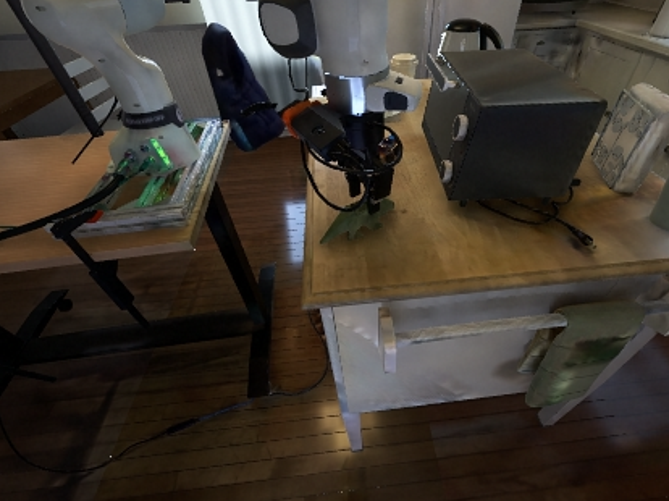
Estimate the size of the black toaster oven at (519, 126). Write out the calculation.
Physical size ≈ 38.7 cm
Edge pixels: (421, 128), (597, 125)
Size in the image = √((597 - 421)² + (128 - 125)²) = 176 px
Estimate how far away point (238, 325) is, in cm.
136.7
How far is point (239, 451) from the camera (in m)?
1.135
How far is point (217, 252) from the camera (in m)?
1.873
